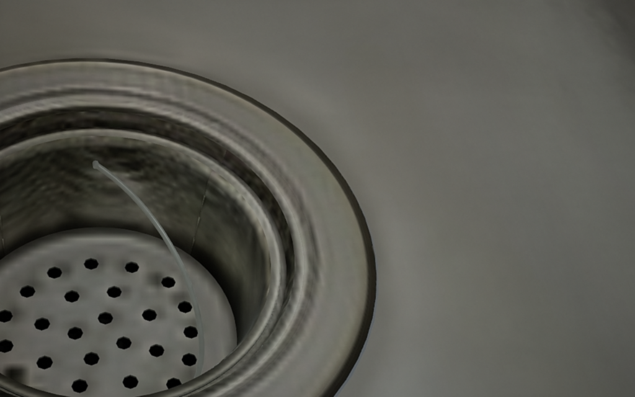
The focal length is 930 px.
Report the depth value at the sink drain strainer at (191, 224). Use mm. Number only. 228
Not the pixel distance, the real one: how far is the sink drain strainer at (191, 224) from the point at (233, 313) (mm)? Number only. 24
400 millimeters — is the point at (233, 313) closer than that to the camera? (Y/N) Y
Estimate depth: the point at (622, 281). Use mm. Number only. 210
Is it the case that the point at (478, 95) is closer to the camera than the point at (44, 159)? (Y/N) N
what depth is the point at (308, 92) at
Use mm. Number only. 232
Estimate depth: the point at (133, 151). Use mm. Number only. 218
